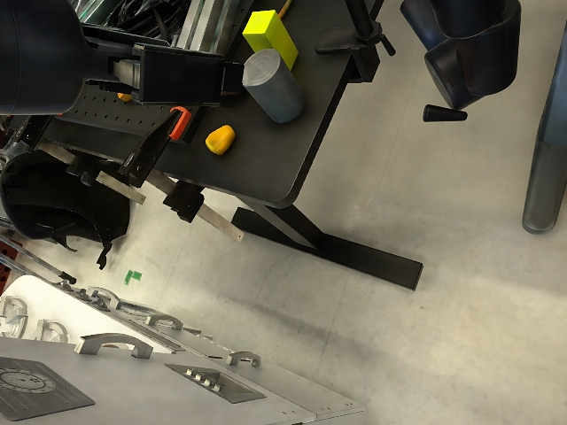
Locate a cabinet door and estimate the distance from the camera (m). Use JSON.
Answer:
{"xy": [180, 333], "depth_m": 0.953}

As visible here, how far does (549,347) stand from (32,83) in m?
0.990

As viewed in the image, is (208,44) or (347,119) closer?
(208,44)

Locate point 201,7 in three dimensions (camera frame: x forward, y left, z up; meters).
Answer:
(0.485, 0.102, 0.254)

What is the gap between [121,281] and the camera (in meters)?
1.432

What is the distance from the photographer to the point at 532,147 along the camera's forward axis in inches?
38.75

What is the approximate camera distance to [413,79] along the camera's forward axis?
3.973ft

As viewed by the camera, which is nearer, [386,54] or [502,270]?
[502,270]

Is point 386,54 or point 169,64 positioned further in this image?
point 386,54

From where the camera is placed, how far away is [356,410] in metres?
0.828

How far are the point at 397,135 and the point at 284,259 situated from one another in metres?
0.500

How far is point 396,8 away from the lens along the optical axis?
4.415ft

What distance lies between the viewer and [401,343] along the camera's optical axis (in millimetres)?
948

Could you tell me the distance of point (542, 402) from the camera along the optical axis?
794 mm

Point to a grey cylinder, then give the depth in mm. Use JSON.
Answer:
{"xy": [263, 79], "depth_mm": 360}

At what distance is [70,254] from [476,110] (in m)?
1.577

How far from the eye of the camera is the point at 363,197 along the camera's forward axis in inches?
44.68

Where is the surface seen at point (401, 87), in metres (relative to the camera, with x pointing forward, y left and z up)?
(1.218, -0.368, 0.390)

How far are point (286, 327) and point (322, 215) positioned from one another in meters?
0.339
